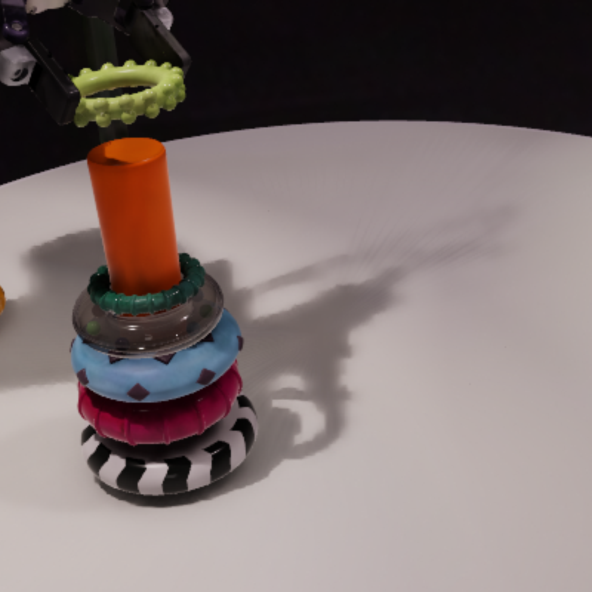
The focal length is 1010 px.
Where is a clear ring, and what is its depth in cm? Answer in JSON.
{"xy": [162, 335], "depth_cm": 52.7}
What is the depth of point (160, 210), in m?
0.523
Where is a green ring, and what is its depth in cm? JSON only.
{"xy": [157, 79], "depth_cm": 51.1}
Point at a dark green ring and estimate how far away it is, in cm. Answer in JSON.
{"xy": [107, 298], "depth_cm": 53.4}
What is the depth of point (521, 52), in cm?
167.1
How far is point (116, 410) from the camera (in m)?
0.552
